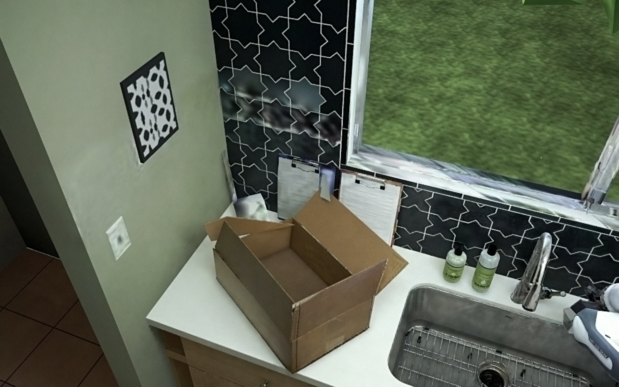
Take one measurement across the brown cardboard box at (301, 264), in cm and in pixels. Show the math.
Physical span ≈ 50.7 cm
Endpoints: (241, 311), (360, 219)
Apparent span = sqrt((360 - 241)^2 + (311 - 219)^2) = 150 px
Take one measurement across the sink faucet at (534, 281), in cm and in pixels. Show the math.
Physical span ≈ 19.1 cm
Endpoints: (522, 307), (551, 249)
Apparent span = sqrt((551 - 522)^2 + (307 - 249)^2) = 65 px
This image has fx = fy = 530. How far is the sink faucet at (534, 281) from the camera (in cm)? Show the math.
Distance = focal length * physical span / apparent span = 530 * 19.1 / 65 = 155.7 cm
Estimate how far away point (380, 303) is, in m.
1.84
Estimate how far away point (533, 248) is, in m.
1.81
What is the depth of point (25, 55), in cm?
107.8
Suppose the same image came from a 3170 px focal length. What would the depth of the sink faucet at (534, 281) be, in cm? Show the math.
Distance = focal length * physical span / apparent span = 3170 * 19.1 / 65 = 931.5 cm
